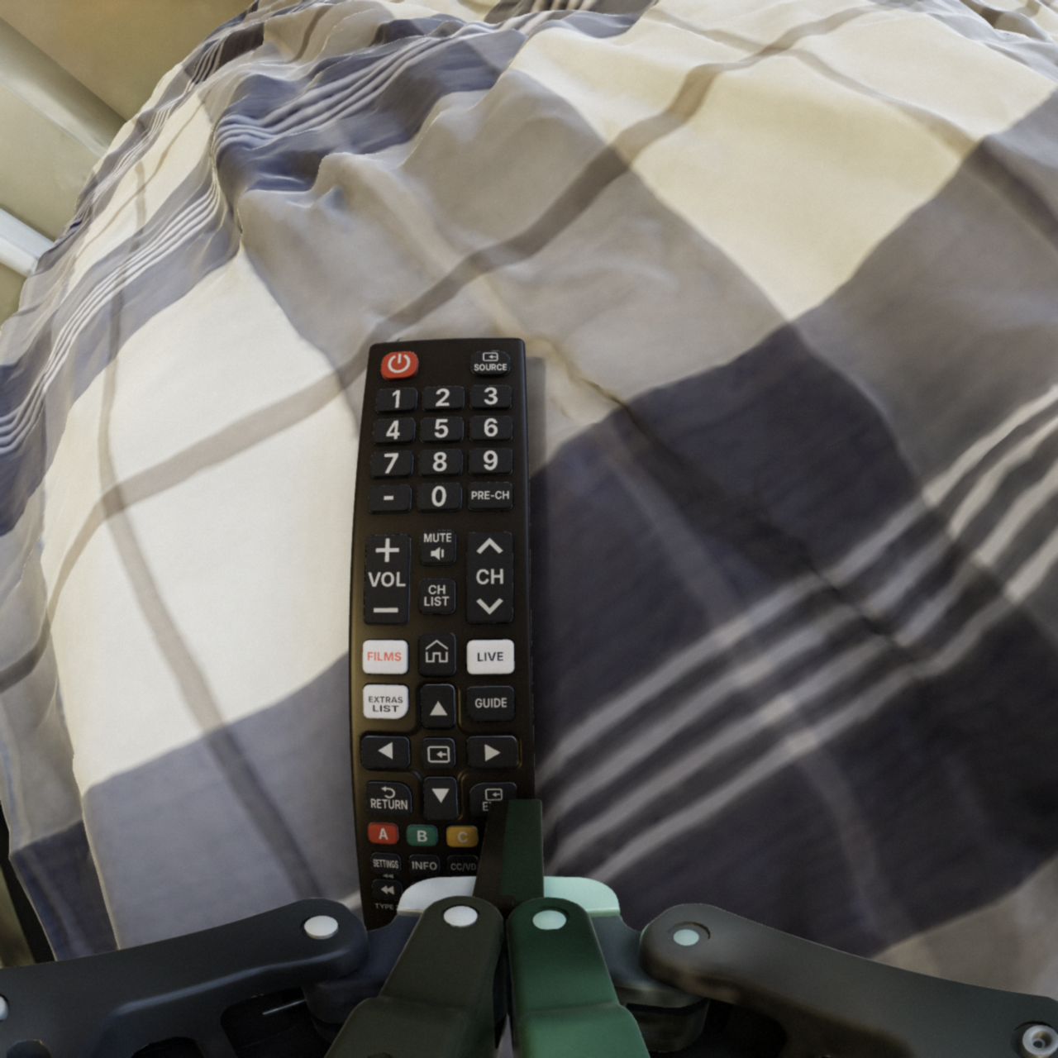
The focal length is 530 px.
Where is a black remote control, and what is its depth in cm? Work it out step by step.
Position in the image: (457, 517)
Opposite edges: (348, 635), (531, 631)
Apparent size = √((531 - 348)² + (635 - 631)²) = 183 px
Actual size ≈ 4.1 cm
Depth = focal length · actual size / apparent size = 530 · 4.1 / 183 = 11.9 cm
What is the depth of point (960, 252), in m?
0.091
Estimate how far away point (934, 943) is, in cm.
7.2
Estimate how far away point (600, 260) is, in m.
0.143
